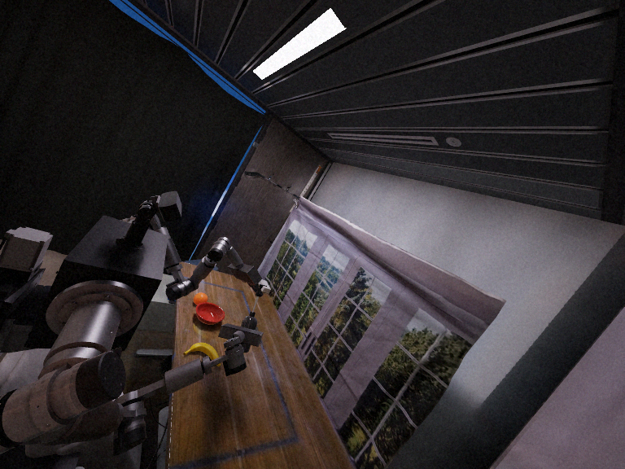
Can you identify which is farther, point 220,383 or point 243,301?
point 243,301

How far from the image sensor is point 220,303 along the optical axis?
1.46 meters

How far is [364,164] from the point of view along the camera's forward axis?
248.3 cm

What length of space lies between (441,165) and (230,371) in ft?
5.53

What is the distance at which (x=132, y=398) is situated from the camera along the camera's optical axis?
568 millimetres

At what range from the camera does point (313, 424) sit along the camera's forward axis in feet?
3.38

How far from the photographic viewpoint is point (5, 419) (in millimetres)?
292

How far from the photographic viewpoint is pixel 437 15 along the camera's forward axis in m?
0.68

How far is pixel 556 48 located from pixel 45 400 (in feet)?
4.20

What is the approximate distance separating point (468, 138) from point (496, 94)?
1.052ft

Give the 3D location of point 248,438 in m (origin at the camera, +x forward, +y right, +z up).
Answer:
(0.828, -0.239, -0.762)

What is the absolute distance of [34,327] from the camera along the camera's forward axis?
18.75 inches

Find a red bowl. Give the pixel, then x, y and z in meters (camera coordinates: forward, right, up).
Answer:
(203, 309), at (1.284, -0.634, -0.436)

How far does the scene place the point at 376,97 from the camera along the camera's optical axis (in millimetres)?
1230

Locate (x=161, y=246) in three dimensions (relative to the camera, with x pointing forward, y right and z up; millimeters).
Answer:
(701, -477, -37)

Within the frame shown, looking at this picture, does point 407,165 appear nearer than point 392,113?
No

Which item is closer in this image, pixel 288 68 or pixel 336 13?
pixel 336 13

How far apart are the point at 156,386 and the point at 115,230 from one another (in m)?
0.45
